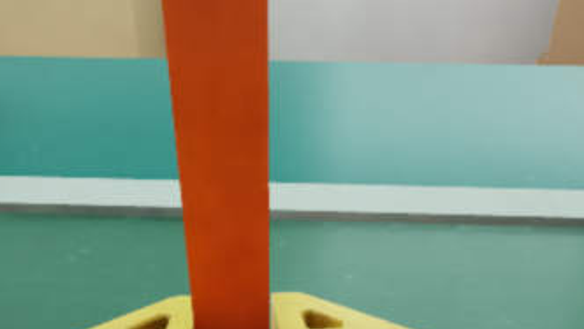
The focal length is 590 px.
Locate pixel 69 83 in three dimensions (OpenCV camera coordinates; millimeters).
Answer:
(-261, -96, 689)

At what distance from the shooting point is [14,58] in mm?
761

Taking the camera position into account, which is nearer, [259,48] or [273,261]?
[259,48]

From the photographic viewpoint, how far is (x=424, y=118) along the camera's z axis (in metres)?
0.607

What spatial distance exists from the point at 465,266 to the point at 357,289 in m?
0.082

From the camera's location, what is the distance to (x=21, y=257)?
42.7 cm

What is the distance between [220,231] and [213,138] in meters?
0.013

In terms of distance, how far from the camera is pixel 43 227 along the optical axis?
1.503 feet

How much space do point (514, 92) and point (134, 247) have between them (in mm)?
460

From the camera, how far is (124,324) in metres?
0.080

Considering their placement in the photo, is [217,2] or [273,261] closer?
[217,2]

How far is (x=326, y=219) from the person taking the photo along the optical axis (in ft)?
1.527

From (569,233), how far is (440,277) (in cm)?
12.1

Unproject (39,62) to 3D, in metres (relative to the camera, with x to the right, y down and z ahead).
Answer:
(-0.323, -0.131, 0.750)

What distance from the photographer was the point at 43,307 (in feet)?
1.260

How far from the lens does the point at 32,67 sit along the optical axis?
73.3cm

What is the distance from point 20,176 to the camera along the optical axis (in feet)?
1.659

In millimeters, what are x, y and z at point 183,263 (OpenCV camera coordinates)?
(-77, 70, 422)

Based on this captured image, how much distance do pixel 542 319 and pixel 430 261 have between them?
8.2 centimetres

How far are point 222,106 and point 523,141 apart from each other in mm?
553
